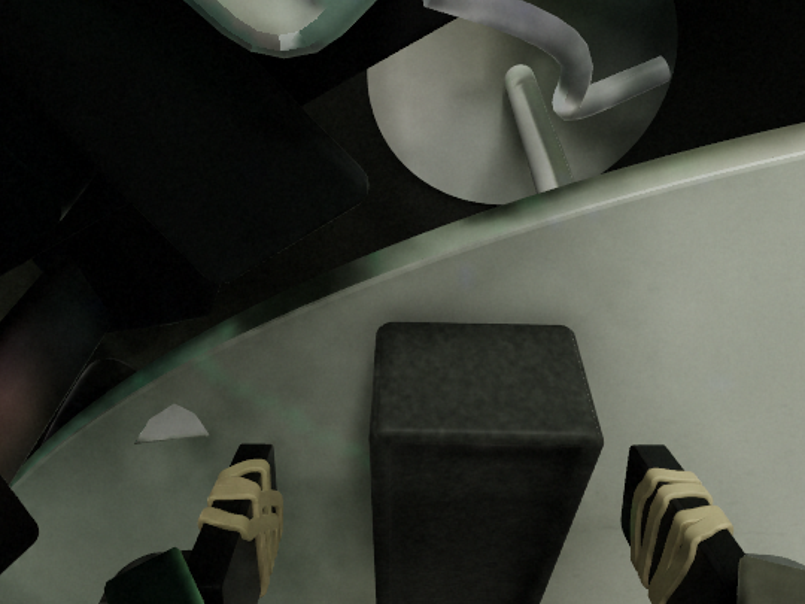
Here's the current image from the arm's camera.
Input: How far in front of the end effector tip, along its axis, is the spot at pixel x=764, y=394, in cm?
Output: 2.6 cm
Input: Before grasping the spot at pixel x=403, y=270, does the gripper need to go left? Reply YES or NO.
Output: YES
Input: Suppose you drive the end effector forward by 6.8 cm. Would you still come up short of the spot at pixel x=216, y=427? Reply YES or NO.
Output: NO
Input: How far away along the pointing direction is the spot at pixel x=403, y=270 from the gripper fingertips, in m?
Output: 0.011 m
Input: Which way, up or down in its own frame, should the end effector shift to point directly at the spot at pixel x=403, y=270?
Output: up
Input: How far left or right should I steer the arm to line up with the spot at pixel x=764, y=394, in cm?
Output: right 8.7 cm
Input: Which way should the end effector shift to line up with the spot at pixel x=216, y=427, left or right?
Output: left
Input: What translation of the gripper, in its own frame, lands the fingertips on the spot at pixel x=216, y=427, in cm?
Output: left 6.5 cm / down 1.5 cm / forward 3.6 cm
